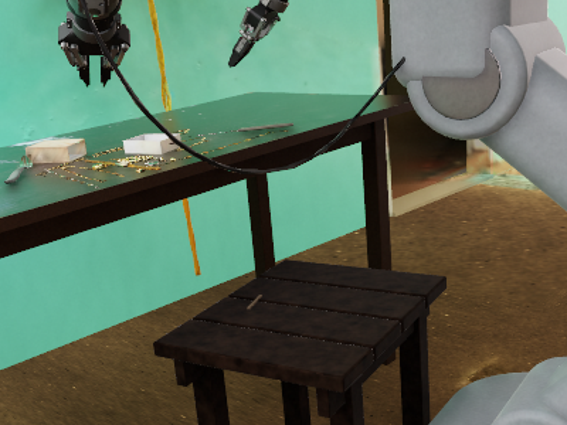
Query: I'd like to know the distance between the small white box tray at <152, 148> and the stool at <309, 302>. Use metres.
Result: The vector from the small white box tray at <152, 148> to the stool at <309, 302> has a length of 0.40 m.
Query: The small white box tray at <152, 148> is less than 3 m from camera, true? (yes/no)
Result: Yes.
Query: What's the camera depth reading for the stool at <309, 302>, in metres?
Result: Seen from the camera, the stool at <309, 302> lies at a depth of 1.35 m.
